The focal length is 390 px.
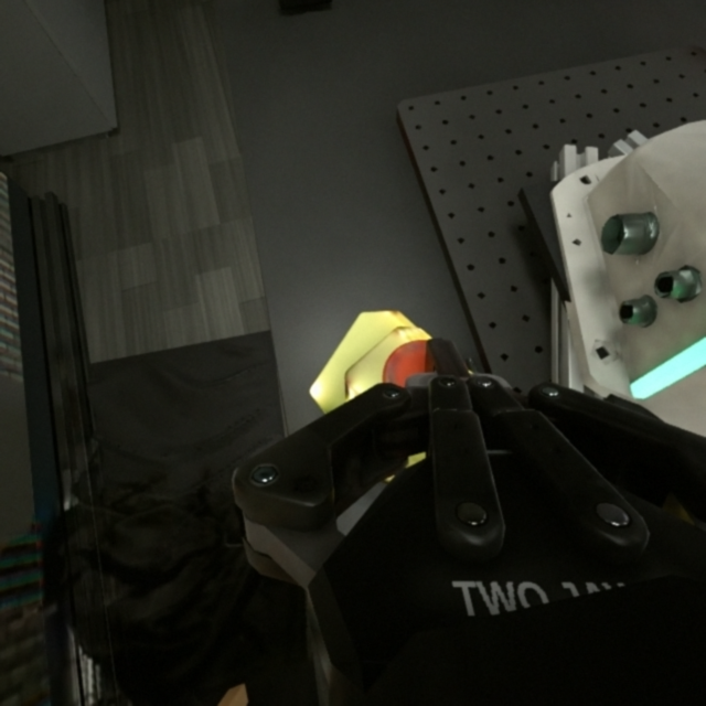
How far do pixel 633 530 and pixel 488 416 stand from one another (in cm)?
4.4

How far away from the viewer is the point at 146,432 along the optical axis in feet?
3.835

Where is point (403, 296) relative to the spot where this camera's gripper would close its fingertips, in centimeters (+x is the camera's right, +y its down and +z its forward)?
(0.4, -4.8, 14.5)

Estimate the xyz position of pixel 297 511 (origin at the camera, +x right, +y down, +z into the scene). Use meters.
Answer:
(-0.012, 0.033, 0.081)

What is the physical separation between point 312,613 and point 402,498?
28 mm

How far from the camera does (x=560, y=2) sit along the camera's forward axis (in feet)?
1.428

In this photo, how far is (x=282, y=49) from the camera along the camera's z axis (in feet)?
1.400

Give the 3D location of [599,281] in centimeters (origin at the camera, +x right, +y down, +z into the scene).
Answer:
(15.8, -4.6, 25.3)

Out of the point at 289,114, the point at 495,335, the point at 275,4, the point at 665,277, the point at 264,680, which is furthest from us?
the point at 264,680

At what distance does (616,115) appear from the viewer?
13.99 inches

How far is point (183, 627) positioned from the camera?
997mm

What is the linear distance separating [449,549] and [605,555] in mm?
27

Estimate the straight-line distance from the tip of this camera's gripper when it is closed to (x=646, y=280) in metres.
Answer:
0.142

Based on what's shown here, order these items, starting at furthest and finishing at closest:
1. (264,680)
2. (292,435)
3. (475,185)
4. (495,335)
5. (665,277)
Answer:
(264,680) → (475,185) → (495,335) → (665,277) → (292,435)

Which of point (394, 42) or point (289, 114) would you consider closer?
point (289, 114)

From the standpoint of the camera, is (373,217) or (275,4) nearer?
(373,217)

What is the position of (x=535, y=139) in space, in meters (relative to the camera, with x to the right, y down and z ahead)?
(0.162, -0.189, 0.349)

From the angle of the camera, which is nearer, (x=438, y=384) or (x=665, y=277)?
(x=438, y=384)

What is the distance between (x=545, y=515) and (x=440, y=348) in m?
0.084

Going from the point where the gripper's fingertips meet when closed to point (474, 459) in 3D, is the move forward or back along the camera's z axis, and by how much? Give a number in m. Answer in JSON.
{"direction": "back", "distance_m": 0.086}

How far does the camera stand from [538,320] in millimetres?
288

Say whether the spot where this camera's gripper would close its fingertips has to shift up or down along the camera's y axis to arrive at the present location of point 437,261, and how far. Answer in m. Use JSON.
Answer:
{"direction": "up", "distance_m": 0.078}

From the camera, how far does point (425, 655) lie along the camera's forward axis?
0.141 feet

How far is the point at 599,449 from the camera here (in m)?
0.116

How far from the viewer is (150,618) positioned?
1.006 meters

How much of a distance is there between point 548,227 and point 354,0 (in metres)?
0.387

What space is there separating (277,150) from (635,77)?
34.4 centimetres
